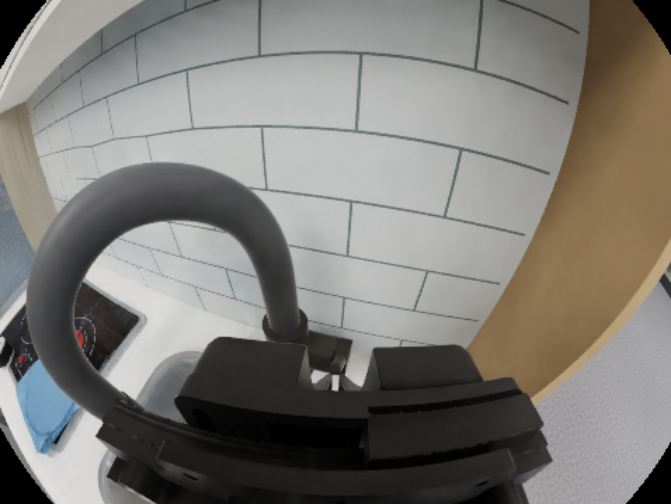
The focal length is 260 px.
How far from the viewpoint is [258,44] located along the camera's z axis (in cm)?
9.6

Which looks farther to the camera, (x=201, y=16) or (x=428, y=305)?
(x=428, y=305)

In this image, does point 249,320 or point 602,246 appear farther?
point 249,320

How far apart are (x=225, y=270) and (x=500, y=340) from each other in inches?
8.09

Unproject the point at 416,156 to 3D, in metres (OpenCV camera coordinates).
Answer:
(0.038, -0.044, 0.114)

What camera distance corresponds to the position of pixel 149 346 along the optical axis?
21.1cm

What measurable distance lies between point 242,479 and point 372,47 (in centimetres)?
13.4

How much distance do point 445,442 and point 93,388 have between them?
0.430 ft

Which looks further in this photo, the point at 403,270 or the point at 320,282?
the point at 320,282

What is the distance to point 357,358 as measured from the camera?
22.3cm

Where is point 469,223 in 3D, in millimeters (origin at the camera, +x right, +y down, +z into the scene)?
(70, -15, 126)

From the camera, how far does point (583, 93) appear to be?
65 mm

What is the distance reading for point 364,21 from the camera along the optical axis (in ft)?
0.267

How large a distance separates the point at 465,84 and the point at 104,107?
25.1 cm

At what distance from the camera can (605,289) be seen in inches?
2.24

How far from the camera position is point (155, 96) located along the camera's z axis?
0.399 feet

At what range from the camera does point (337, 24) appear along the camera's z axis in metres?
0.084
